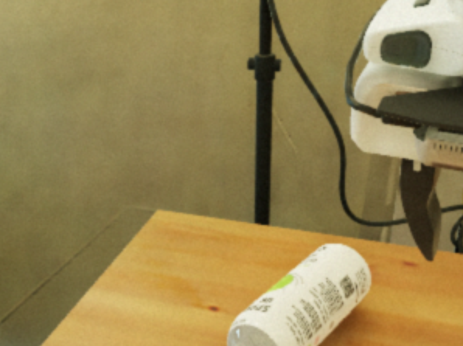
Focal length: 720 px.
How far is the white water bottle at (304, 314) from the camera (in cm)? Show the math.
Actual span ≈ 6.0 cm
Edges: (275, 284), (326, 336)
Span in the image = sqrt((326 - 275)^2 + (336 - 284)^2) = 73 px
Distance = focal length * actual span / span in the image = 720 * 6.0 / 73 = 59.2 cm
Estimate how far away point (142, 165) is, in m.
1.220
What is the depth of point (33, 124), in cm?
111.2
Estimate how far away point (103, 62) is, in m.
1.112
